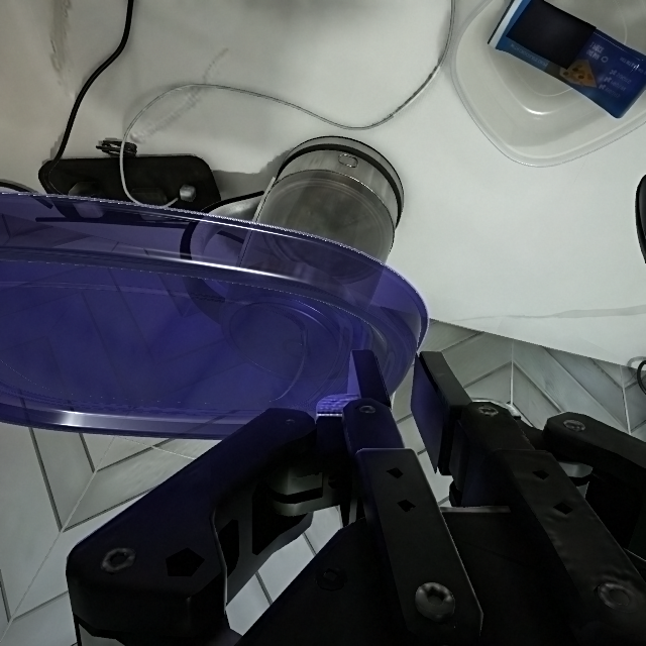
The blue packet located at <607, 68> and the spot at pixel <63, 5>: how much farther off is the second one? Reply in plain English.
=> The gap is 11.2 centimetres.
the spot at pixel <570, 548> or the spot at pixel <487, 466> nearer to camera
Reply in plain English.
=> Looks like the spot at pixel <570, 548>.
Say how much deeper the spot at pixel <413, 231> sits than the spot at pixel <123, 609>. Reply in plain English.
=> It's 58.0 centimetres farther away.
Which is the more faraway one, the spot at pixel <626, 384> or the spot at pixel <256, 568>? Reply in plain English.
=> The spot at pixel <626, 384> is further.
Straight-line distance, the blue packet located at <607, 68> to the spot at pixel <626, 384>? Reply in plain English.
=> Roughly 44.2 centimetres in a straight line.
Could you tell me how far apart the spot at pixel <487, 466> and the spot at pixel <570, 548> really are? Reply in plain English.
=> ~2.9 centimetres
